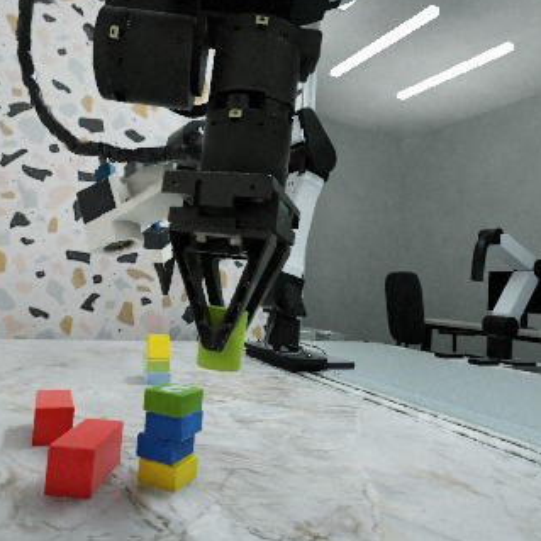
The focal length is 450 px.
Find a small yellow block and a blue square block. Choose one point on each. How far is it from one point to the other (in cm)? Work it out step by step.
Small yellow block: at (145, 475), depth: about 28.3 cm
Blue square block: at (194, 426), depth: about 29.1 cm
Gap in the image plane: about 4.1 cm
Depth gap = 29.1 - 28.3 = 0.8 cm
Total distance = sqrt(gap in the image plane^2 + depth gap^2) = sqrt(4.1^2 + 0.8^2) = 4.2 cm
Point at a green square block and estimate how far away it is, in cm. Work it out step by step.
Position in the image: (163, 394)
Edge pixels: (144, 394), (201, 405)
Span in pixels = sqrt((201 - 144)^2 + (405 - 394)^2) = 58 px
Real span: about 3.8 cm
Depth = focal length * real span / span in pixels = 450 * 3.8 / 58 = 29.5 cm
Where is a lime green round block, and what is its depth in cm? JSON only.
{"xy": [226, 358], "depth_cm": 26.9}
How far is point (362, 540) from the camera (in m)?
0.237
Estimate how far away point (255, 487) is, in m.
0.292
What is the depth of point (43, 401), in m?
0.353
